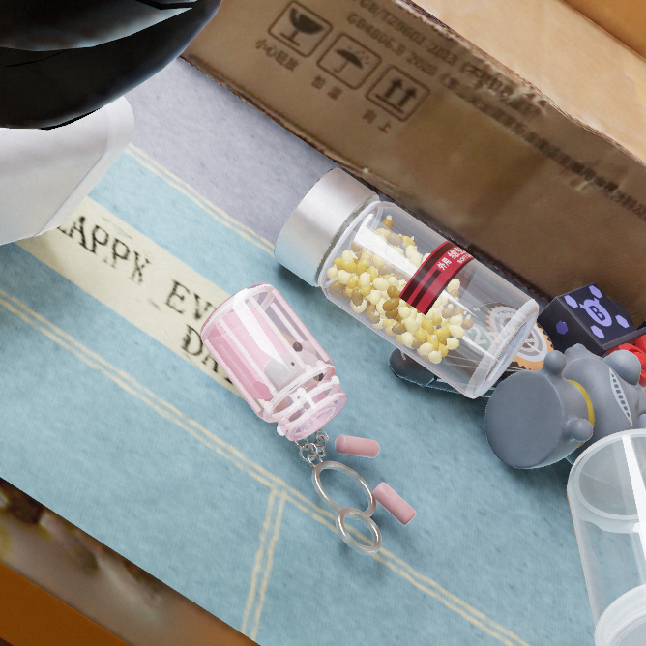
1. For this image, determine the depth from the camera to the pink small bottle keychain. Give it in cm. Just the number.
91.0
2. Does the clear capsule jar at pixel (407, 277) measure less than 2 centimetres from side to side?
No.
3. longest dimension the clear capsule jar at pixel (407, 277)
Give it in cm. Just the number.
8.0
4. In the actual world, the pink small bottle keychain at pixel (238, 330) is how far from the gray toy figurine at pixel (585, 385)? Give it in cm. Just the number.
15.8
